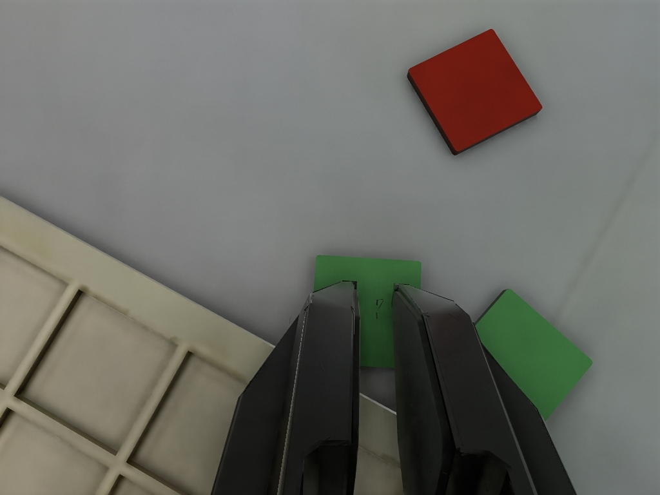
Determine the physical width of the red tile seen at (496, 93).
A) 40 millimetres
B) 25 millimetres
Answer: B
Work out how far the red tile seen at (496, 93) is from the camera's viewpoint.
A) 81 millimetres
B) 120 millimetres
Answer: B
